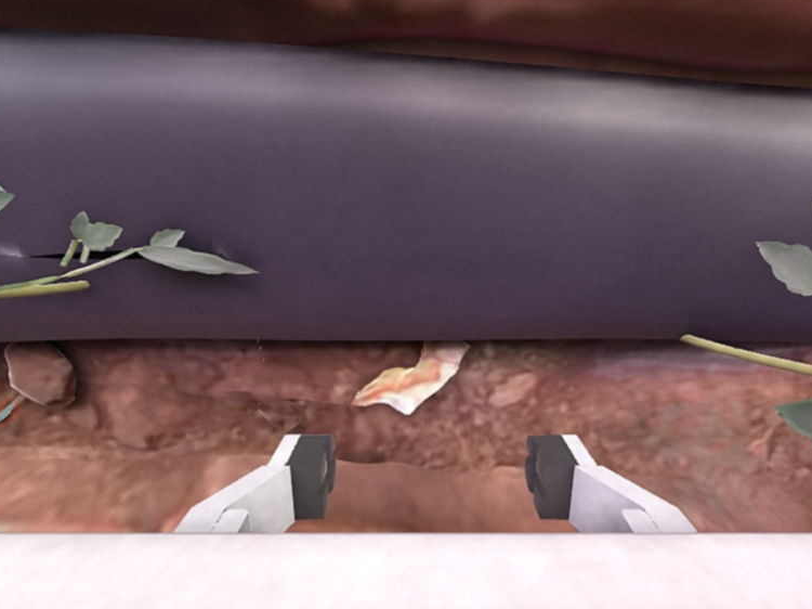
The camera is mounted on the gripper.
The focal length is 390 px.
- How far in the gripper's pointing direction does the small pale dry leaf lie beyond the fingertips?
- 0.068 m
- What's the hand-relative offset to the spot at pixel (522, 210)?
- right: 0.039 m, up: 0.075 m, forward: 0.056 m
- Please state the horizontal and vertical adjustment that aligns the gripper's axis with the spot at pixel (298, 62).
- left: 0.051 m, up: 0.131 m
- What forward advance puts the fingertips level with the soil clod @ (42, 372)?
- 0.066 m
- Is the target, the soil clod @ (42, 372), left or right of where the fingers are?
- left
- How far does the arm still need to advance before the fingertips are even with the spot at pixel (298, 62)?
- 0.059 m
